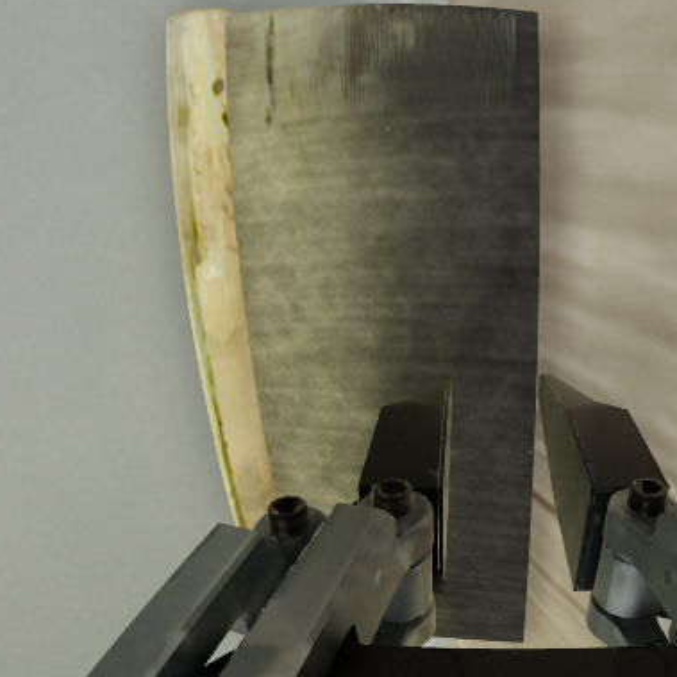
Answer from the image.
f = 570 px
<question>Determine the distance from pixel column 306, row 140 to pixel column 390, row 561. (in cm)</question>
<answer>10.3 cm</answer>
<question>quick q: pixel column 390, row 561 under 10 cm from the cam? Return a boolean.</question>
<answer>true</answer>
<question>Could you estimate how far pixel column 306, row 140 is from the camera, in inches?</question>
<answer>5.2 in</answer>
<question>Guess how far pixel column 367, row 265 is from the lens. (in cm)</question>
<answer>13.7 cm</answer>
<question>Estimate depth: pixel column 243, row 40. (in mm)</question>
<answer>129 mm</answer>
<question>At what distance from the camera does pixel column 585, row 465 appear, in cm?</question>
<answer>7.6 cm</answer>
